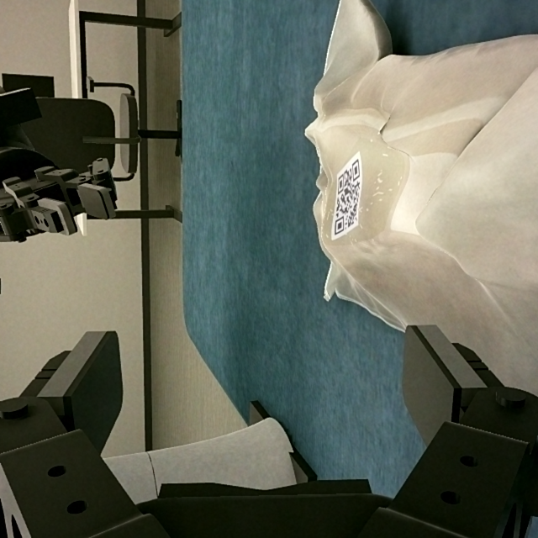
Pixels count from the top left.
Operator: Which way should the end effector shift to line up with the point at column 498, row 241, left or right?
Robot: right
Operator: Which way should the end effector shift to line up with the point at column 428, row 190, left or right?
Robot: right
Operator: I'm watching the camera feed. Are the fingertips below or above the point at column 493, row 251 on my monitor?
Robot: below
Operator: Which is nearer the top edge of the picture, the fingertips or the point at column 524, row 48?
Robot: the point at column 524, row 48
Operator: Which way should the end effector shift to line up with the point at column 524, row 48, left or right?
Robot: right
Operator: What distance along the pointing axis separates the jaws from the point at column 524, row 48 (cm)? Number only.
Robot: 13.8
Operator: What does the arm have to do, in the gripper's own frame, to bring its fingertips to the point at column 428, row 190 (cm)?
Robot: right: 7.5, then up: 2.6, then forward: 12.1
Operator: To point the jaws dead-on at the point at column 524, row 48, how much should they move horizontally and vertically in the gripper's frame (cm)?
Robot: right: 11.9, then up: 8.8
